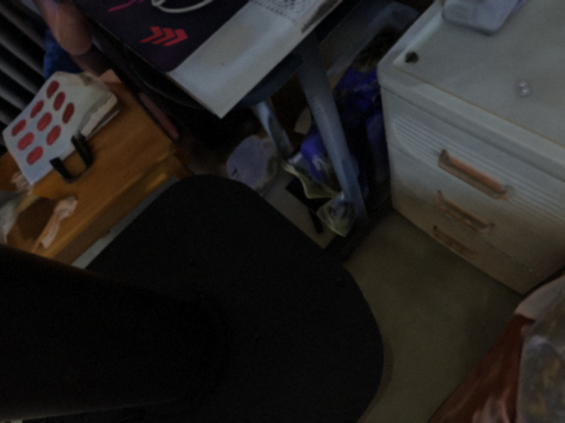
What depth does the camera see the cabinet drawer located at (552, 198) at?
17.3 in
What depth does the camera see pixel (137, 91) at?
46.3 in
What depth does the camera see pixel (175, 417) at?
22.3 in
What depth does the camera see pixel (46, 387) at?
13.2 in
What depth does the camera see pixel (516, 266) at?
26.4 in
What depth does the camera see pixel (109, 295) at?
16.1 in
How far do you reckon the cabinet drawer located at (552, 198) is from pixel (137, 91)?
46.0 in
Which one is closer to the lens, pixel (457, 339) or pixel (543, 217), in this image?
pixel (543, 217)
